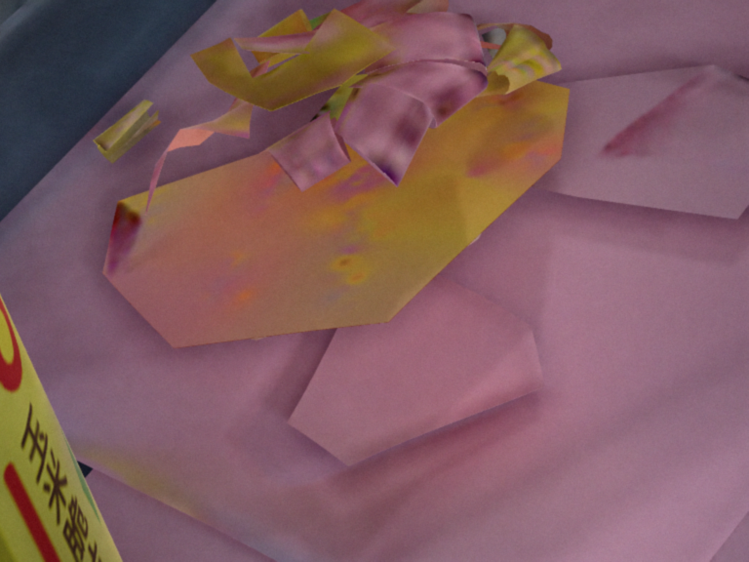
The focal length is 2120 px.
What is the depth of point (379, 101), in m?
0.447
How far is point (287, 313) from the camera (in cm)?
44.9
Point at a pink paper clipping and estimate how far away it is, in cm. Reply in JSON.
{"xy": [423, 376], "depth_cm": 44.8}
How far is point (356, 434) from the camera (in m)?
0.439
